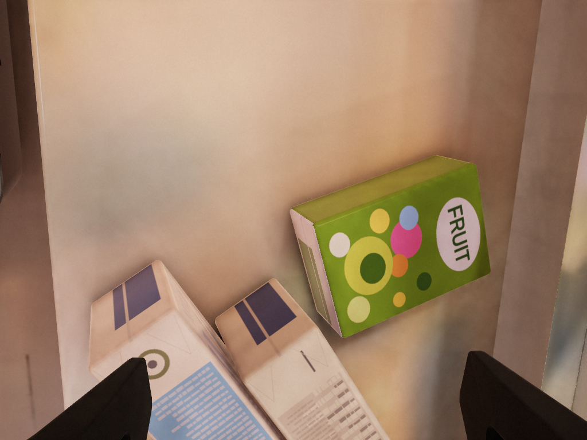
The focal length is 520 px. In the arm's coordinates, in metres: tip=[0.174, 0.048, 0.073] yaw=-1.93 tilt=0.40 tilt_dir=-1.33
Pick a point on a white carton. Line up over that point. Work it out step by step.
White carton: pixel (258, 331)
Spot straight below the gripper: (189, 209)
Error right in the picture ≈ 0.023 m
Error up in the picture ≈ -0.051 m
Picture right, in the arm's axes = (cos(yaw), sin(yaw)) = (cos(-1.93), sin(-1.93)) = (-0.352, -0.936)
Picture up, in the arm's axes = (-sin(yaw), cos(yaw)) = (0.936, -0.352)
Move = error right × picture right + error up × picture up = 0.023 × (-0.352, -0.936) + (-0.051) × (0.936, -0.352) = (-0.056, -0.004) m
New position = tip + move = (0.174, 0.048) + (-0.056, -0.004) = (0.118, 0.044) m
Length of the move = √((-0.056)² + (-0.004)²) = 0.056 m
Lined up before moving (within 0.02 m)? 0.056 ≥ 0.02, so no
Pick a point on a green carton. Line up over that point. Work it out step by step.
Green carton: pixel (437, 203)
Spot straight below the gripper: (189, 209)
Error right in the picture ≈ 0.117 m
Error up in the picture ≈ 0.002 m
Picture right, in the arm's axes = (cos(yaw), sin(yaw)) = (cos(-1.93), sin(-1.93)) = (-0.352, -0.936)
Picture up, in the arm's axes = (-sin(yaw), cos(yaw)) = (0.936, -0.352)
Move = error right × picture right + error up × picture up = 0.117 × (-0.352, -0.936) + 0.002 × (0.936, -0.352) = (-0.039, -0.110) m
New position = tip + move = (0.174, 0.048) + (-0.039, -0.110) = (0.135, -0.062) m
Length of the move = √((-0.039)² + (-0.110)²) = 0.117 m
Lined up before moving (within 0.02 m)? 0.117 ≥ 0.02, so no
